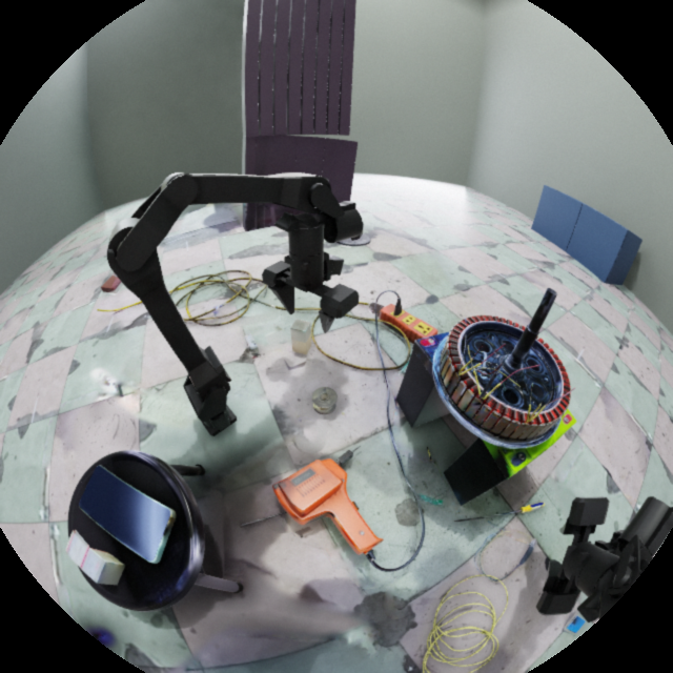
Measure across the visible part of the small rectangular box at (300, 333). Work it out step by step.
Real size ≈ 8.1 cm
Endpoints: (300, 319), (300, 353)
Apparent size = 353 - 319 = 34 px
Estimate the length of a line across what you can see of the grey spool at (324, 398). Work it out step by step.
Real size ≈ 5.4 cm
Endpoints: (324, 386), (324, 414)
Apparent size = 414 - 386 = 28 px
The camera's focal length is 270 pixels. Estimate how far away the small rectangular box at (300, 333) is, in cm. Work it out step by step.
Distance from the camera = focal length × real size / apparent size = 270 × 8.1 / 34 = 64.3 cm
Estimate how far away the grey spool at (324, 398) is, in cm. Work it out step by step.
Distance from the camera = focal length × real size / apparent size = 270 × 5.4 / 28 = 52.1 cm
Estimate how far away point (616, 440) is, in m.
0.403
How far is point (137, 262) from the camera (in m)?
0.215
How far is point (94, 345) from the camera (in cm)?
60.7
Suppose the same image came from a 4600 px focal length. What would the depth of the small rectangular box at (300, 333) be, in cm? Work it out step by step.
Distance from the camera = focal length × real size / apparent size = 4600 × 8.1 / 34 = 1095.9 cm
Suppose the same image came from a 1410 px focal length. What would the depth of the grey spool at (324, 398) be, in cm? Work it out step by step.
Distance from the camera = focal length × real size / apparent size = 1410 × 5.4 / 28 = 271.9 cm
